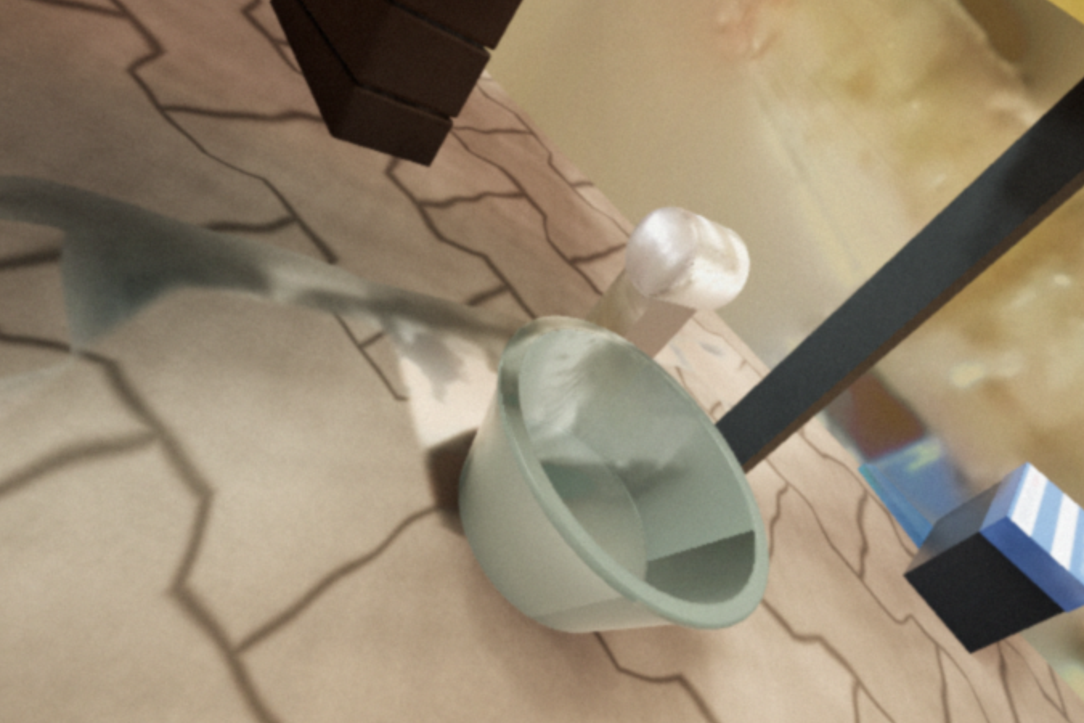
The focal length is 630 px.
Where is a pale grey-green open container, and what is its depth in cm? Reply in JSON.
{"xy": [625, 489], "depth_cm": 47.0}
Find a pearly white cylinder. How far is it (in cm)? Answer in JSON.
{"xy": [702, 262], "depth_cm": 46.8}
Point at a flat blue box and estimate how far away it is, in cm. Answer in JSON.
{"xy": [912, 516], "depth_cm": 85.2}
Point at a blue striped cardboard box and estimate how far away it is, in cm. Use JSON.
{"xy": [1038, 508], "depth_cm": 69.9}
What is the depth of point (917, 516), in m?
0.864
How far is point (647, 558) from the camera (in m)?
0.434
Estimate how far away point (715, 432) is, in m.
0.453
